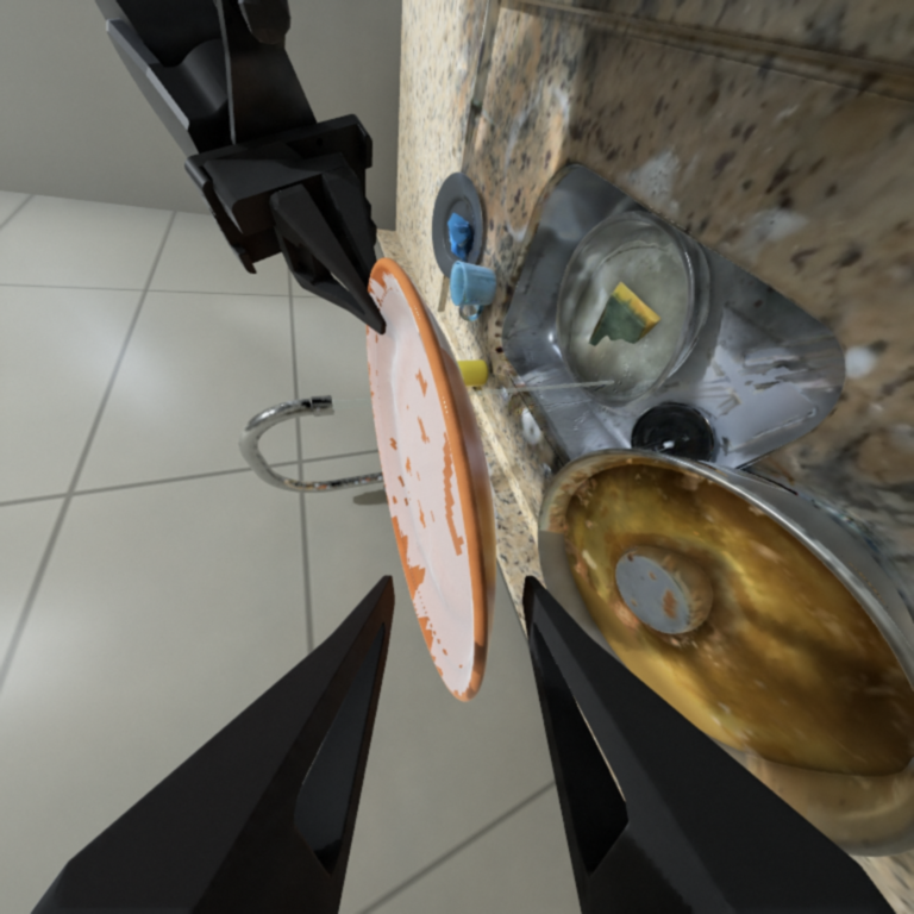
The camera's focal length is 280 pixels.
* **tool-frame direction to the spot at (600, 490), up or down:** down
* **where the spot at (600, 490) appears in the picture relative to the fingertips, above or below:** above
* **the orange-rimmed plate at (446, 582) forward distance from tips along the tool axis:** 5.4 centimeters
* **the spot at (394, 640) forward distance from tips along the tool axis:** 19.2 centimeters
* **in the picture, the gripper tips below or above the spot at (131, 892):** above
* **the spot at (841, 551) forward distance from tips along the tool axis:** 5.3 centimeters
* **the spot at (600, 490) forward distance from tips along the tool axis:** 20.8 centimeters
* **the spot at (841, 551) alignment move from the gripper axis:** right: 23.2 centimeters, then down: 3.3 centimeters
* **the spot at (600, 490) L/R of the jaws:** right
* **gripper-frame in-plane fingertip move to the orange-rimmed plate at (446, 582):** left: 0.7 centimeters, then down: 5.9 centimeters
